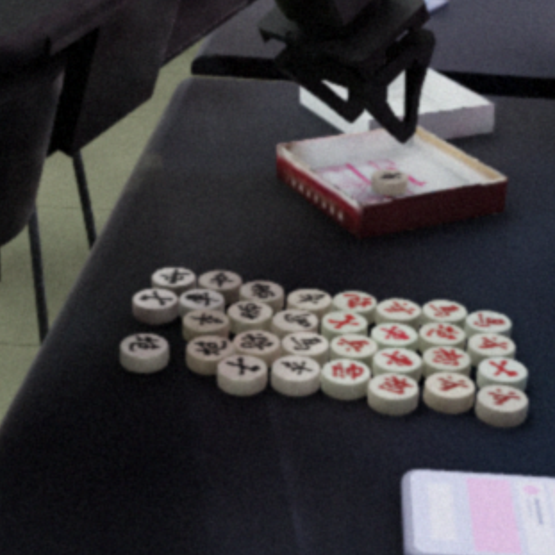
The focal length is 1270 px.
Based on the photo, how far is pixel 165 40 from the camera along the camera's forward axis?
62.9cm

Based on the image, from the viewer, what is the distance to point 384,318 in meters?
0.733

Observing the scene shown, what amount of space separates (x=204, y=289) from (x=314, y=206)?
169mm

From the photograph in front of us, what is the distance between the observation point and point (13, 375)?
6.921ft

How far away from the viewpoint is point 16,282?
2415 mm

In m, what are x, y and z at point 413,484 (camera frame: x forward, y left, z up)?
(0.587, -0.063, -0.096)

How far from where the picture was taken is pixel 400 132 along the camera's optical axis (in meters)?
0.868

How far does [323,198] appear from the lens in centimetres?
88.3

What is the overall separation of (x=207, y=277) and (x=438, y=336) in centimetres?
14.8

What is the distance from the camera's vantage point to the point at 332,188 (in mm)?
869

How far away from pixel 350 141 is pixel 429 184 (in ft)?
0.238

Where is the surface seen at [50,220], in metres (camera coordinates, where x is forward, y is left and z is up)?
(2.679, 0.476, 0.119)

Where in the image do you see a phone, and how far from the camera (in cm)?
(525, 532), 55.7 cm

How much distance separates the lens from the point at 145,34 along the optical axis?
0.603 metres
